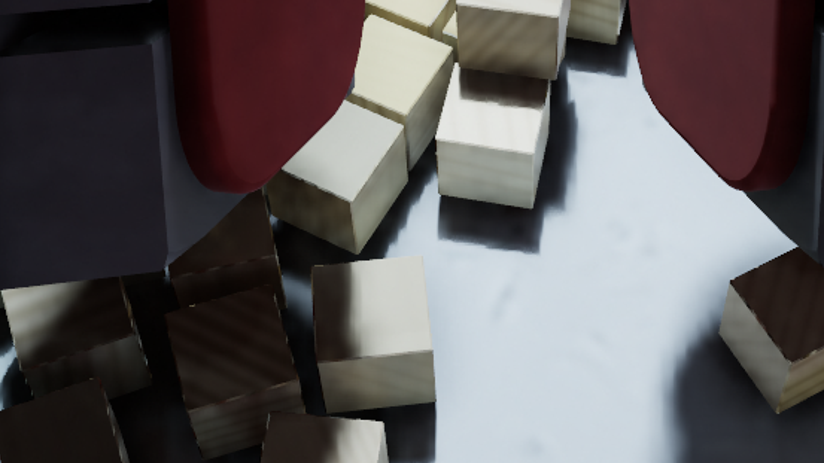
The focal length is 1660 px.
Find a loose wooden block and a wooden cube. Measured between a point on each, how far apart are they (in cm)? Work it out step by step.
Loose wooden block: pixel (364, 332), depth: about 14.8 cm
Wooden cube: pixel (528, 9), depth: about 15.9 cm
Difference across the image: about 3.3 cm
Depth difference = 15.9 - 14.8 = 1.1 cm
Total distance = sqrt(difference across the image^2 + depth difference^2) = sqrt(3.3^2 + 1.1^2) = 3.5 cm
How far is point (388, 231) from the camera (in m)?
0.17
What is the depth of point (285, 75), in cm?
11.9
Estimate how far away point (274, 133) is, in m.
0.12
